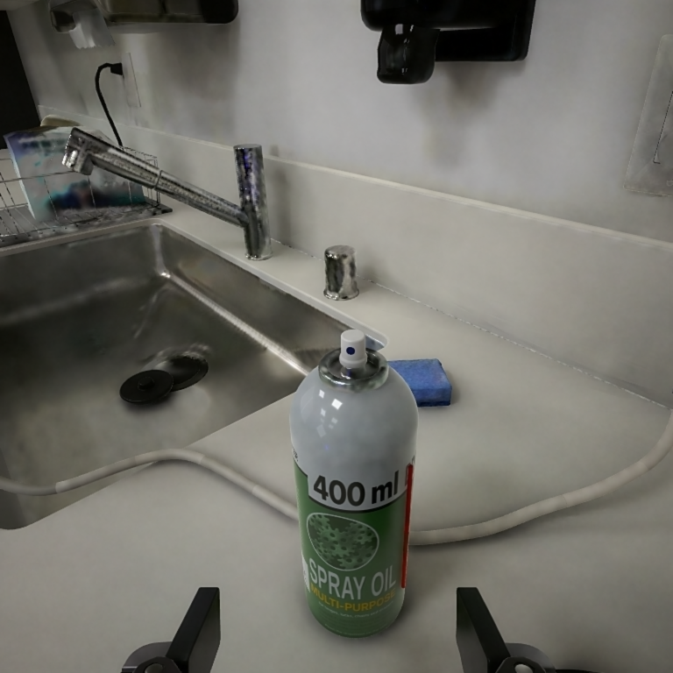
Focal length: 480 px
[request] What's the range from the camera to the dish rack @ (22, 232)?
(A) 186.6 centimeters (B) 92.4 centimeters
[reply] (B) 92.4 centimeters
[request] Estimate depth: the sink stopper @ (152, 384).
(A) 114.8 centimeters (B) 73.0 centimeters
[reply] (B) 73.0 centimeters
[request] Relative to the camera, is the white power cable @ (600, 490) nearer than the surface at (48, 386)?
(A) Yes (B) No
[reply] (A) Yes
